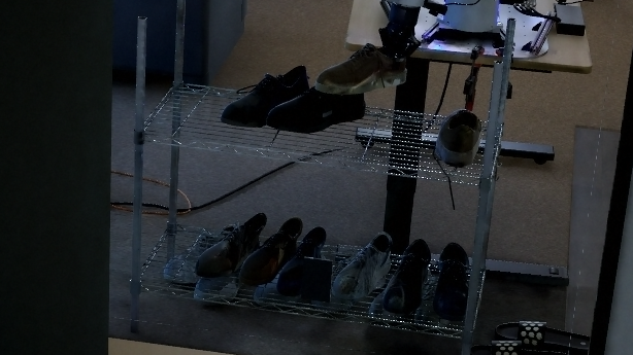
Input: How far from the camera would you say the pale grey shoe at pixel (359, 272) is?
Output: roughly 4.39 m
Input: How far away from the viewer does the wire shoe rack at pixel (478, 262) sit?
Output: roughly 4.18 m
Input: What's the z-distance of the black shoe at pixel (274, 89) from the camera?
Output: roughly 4.35 m
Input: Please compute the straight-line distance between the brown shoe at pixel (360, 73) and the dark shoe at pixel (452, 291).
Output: roughly 0.63 m
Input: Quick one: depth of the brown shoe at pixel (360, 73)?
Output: roughly 4.19 m
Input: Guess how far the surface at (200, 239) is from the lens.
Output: roughly 4.79 m
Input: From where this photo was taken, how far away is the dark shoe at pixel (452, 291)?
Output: roughly 4.32 m
